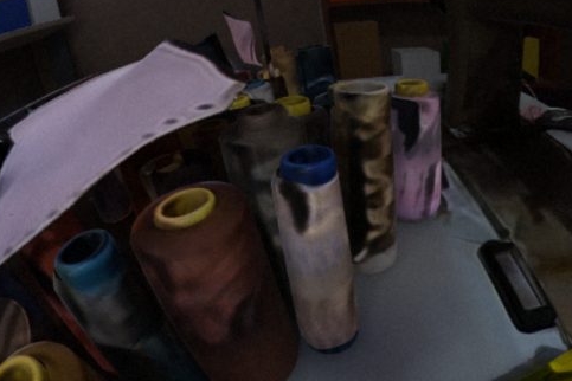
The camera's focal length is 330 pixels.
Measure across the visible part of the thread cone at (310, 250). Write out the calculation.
Real span ≈ 2.8 cm
Endpoints: (284, 255), (349, 245)
Span in the image = √((349 - 284)² + (255 - 245)²) = 66 px
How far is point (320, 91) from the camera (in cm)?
40.7
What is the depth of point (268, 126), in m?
0.146
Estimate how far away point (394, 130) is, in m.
0.214
